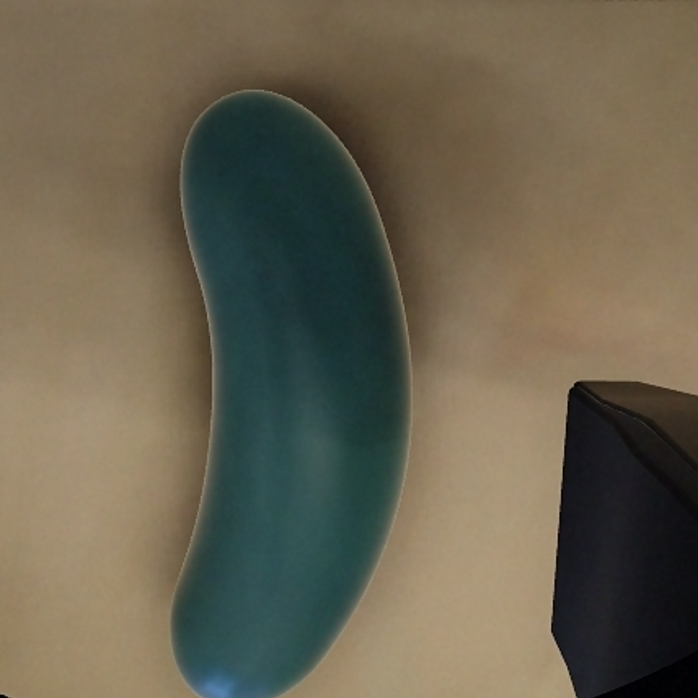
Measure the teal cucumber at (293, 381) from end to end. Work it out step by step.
True size ≈ 6.5 cm
Edge pixels: (286, 693), (301, 104)
Size in pixels = sqrt((301 - 286)^2 + (693 - 104)^2) = 589 px
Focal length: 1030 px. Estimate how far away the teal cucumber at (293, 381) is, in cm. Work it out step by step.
Distance = focal length * true size / size in pixels = 1030 * 6.5 / 589 = 11.4 cm
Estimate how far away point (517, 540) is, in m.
0.136
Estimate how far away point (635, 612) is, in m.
0.063
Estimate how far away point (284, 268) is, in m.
0.100
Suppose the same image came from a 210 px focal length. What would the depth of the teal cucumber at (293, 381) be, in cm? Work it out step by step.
Distance = focal length * true size / size in pixels = 210 * 6.5 / 589 = 2.3 cm
